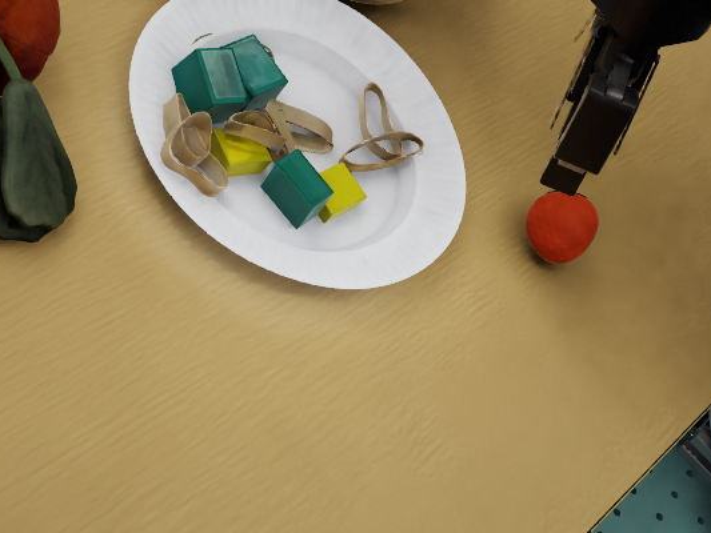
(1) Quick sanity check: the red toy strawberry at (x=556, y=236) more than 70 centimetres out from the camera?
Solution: yes
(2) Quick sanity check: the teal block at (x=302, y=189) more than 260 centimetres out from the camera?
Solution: no
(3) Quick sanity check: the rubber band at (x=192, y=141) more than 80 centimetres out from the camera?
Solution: yes
